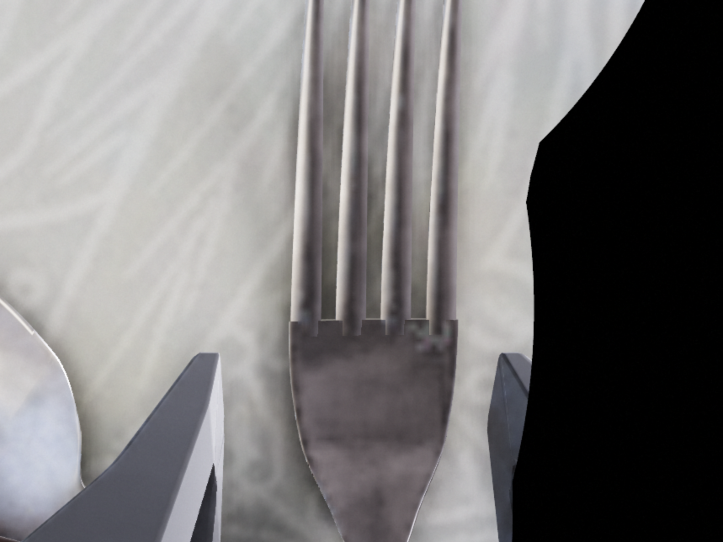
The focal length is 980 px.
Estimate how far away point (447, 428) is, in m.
0.14
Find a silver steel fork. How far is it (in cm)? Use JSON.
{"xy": [402, 406], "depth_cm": 14.2}
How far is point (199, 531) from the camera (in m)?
0.12
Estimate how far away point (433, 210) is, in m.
0.14
